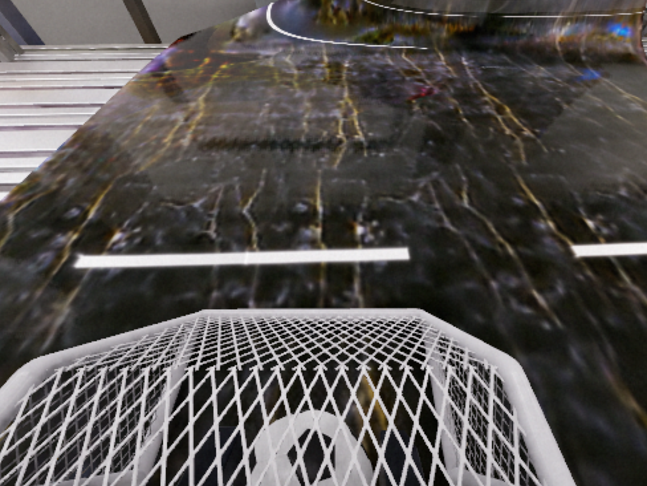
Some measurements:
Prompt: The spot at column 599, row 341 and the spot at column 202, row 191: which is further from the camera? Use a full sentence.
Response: In terms of distance to the camera, between the spot at column 599, row 341 and the spot at column 202, row 191 the larger belongs to the spot at column 202, row 191.

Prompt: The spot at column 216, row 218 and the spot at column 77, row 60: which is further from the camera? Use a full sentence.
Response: In terms of distance to the camera, between the spot at column 216, row 218 and the spot at column 77, row 60 the larger belongs to the spot at column 77, row 60.

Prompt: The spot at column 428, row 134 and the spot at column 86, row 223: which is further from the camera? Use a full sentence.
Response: In terms of distance to the camera, between the spot at column 428, row 134 and the spot at column 86, row 223 the larger belongs to the spot at column 428, row 134.

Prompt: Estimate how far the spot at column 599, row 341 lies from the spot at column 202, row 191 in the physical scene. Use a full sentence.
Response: The actual distance between the spot at column 202, row 191 and the spot at column 599, row 341 is close to 24.1 cm.

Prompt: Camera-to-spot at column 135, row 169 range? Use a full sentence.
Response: From the viewpoint of this photo, the spot at column 135, row 169 is 21.0 cm away.

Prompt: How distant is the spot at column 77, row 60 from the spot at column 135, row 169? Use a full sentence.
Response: The distance separating the spot at column 135, row 169 and the spot at column 77, row 60 is roughly 29.1 cm.

